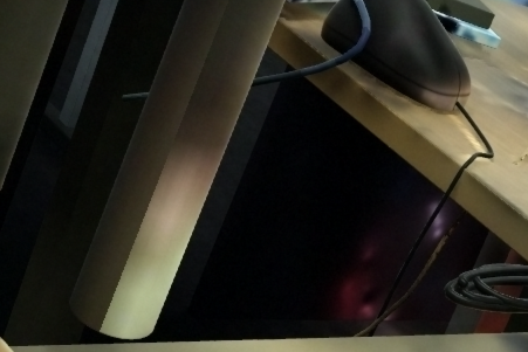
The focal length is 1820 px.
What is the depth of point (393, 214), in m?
2.71
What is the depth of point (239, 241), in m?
2.55
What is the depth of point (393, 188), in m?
2.68
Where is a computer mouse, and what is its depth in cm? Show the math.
Position in the image: (405, 42)
Edge pixels: (385, 84), (434, 11)
Size in the image = √((434 - 385)² + (84 - 11)²) = 88 px
Actual size ≈ 6.9 cm
Depth = focal length · actual size / size in the image = 1820 · 6.9 / 88 = 142.7 cm
